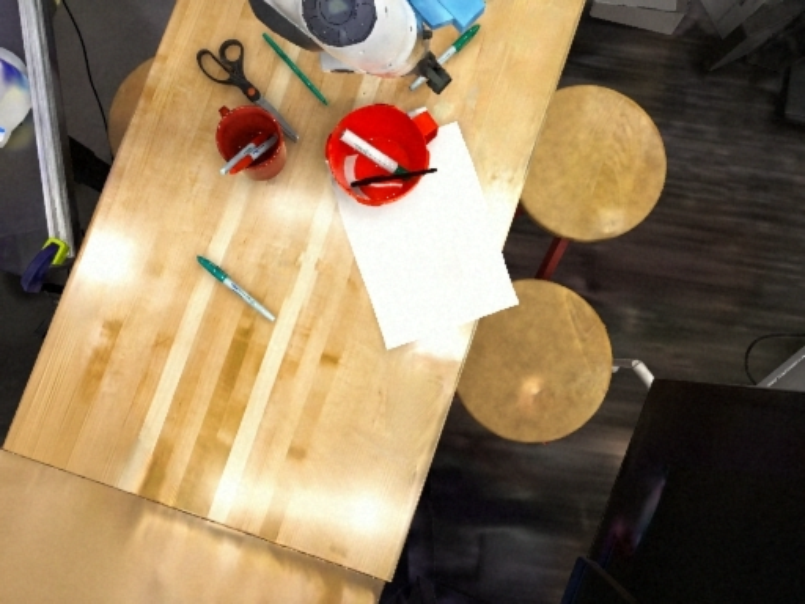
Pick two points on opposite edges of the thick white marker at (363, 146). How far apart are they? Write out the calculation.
Actual size ≈ 9.5 cm
Opposite edges: (341, 132), (396, 169)
Size in pixels = sqrt((396 - 341)^2 + (169 - 132)^2) = 66 px
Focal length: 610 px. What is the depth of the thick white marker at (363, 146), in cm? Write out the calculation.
Distance from the camera = focal length * actual size / size in pixels = 610 * 9.5 / 66 = 87.8 cm
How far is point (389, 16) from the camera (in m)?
0.579
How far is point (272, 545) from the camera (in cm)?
87.3
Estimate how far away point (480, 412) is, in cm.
121.7
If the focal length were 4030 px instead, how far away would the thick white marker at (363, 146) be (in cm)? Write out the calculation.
Distance from the camera = focal length * actual size / size in pixels = 4030 * 9.5 / 66 = 580.1 cm
